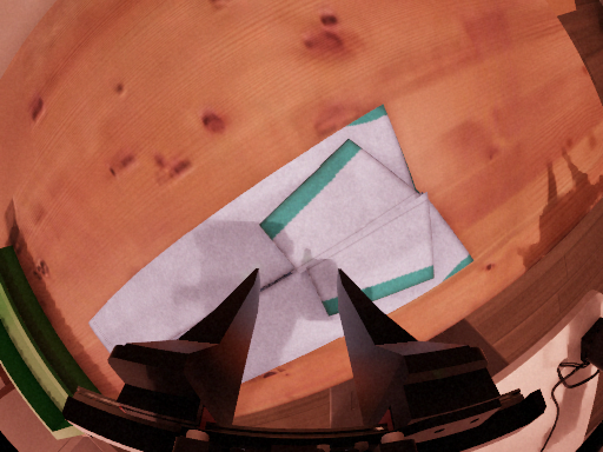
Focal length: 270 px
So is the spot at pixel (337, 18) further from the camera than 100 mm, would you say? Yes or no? yes
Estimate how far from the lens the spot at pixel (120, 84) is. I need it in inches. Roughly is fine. 9 in
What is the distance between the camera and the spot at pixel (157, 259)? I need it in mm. 253 mm
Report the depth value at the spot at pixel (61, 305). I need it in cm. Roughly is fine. 29 cm
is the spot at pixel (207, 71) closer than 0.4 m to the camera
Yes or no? yes
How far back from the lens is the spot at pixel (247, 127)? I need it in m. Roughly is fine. 0.24 m
